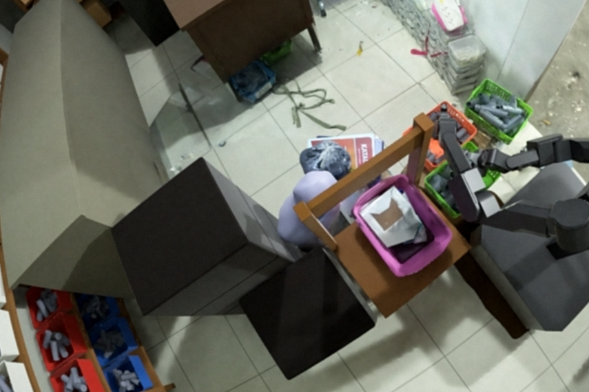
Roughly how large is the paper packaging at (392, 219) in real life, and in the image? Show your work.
Real span ≈ 18.8 cm
Edge pixels: (376, 199), (409, 239)
Span in pixels = √((409 − 376)² + (239 − 199)²) = 52 px
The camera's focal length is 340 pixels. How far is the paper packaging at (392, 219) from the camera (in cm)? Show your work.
Depth = focal length × real span / span in pixels = 340 × 18.8 / 52 = 122.9 cm
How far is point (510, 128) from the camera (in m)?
1.428
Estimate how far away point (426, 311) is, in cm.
148.5
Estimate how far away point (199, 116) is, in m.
2.057
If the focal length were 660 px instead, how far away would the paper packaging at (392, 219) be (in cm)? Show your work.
Depth = focal length × real span / span in pixels = 660 × 18.8 / 52 = 238.6 cm
